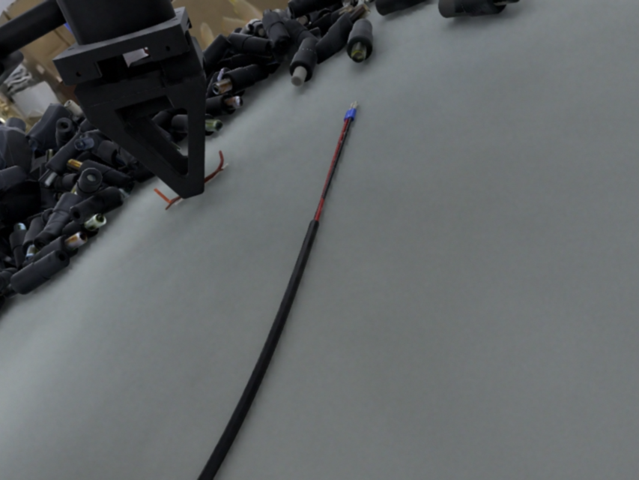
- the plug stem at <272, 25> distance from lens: 444 mm
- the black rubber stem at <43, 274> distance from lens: 392 mm
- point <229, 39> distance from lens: 454 mm
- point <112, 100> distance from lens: 284 mm
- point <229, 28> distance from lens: 680 mm
